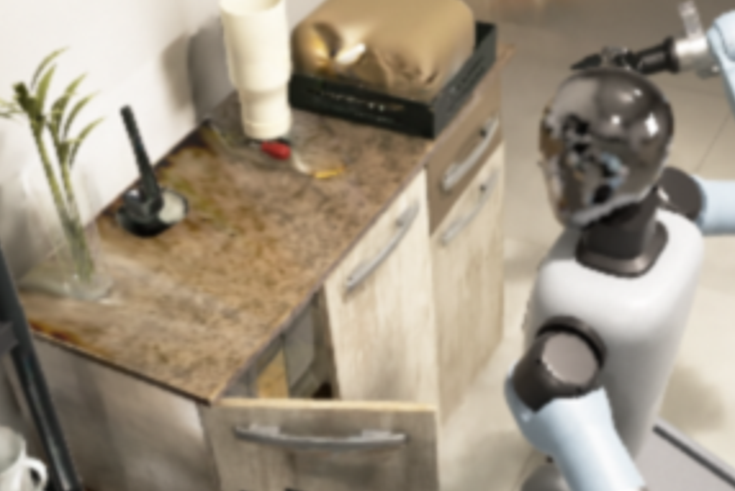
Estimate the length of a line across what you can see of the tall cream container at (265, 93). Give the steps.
Physical size ≈ 10.4 cm
Opposite edges: (228, 64), (290, 58)
Size in the image = sqrt((290 - 228)^2 + (64 - 58)^2) = 62 px
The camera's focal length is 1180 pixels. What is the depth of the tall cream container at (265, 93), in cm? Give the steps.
Distance from the camera = focal length * physical size / size in the image = 1180 * 10.4 / 62 = 197.9 cm
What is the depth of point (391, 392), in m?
2.239
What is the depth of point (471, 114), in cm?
217.1
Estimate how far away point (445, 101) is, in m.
2.029
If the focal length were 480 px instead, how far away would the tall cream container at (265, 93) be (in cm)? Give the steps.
Distance from the camera = focal length * physical size / size in the image = 480 * 10.4 / 62 = 80.5 cm
